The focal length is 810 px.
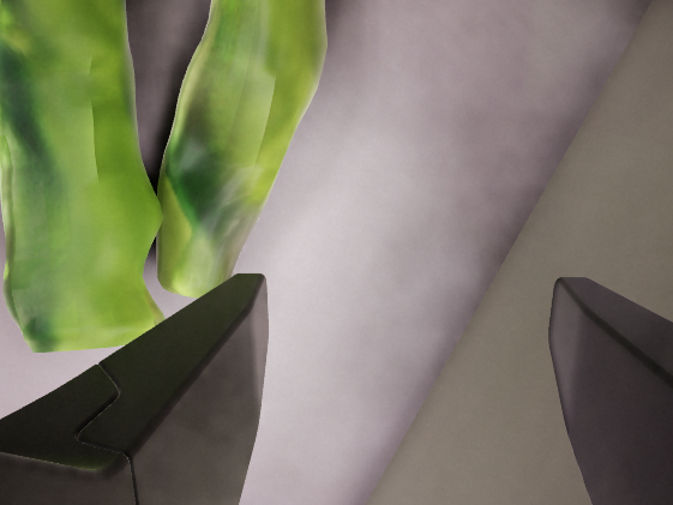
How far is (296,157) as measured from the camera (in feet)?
0.818

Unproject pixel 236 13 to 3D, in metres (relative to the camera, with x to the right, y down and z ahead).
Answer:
(-0.026, -0.062, 0.208)

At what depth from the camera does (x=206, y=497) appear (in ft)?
0.277

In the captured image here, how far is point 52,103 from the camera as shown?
0.202 m

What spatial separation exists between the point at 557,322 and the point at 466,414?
137 mm

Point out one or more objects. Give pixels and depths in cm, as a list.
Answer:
- green pepper (92, 214): 20.4 cm

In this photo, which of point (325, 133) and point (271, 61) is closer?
point (271, 61)

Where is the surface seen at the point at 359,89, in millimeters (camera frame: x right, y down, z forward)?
(7, -50, 248)

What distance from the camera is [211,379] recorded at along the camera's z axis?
0.273 ft

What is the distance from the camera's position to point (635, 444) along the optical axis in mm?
85

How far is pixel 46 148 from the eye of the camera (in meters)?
0.207

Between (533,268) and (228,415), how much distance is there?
0.170m

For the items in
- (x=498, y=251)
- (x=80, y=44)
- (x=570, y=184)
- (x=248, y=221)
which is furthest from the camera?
(x=498, y=251)

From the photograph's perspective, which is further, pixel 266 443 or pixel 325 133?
pixel 266 443

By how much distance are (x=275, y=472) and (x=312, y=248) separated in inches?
3.07

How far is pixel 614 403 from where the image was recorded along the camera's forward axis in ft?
0.293

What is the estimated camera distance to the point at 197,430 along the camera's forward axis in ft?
0.261

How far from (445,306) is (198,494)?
0.196m
